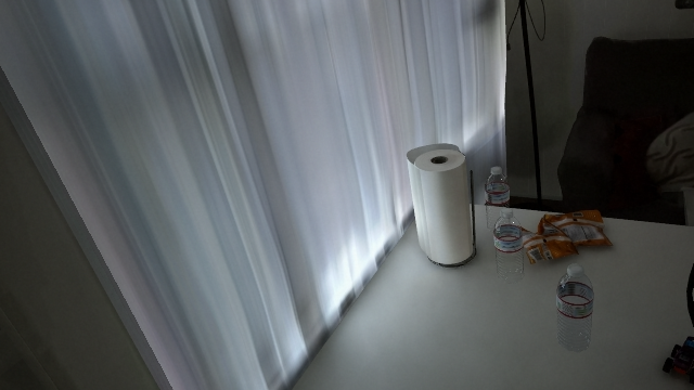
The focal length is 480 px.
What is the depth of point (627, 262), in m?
1.153
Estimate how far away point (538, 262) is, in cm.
121.3
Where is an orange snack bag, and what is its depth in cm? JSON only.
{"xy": [548, 241], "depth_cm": 121.4}
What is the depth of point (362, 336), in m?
1.106
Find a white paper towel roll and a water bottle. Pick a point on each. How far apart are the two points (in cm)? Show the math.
White paper towel roll: pixel (444, 168), depth ~ 113.2 cm
Water bottle: pixel (570, 322), depth ~ 92.0 cm
Gap in the image plane ~ 36.6 cm
Depth gap = 113.2 - 92.0 = 21.2 cm
Straight-line distance = sqrt(gap in the image plane**2 + depth gap**2) = sqrt(36.6**2 + 21.2**2) = 42.3 cm
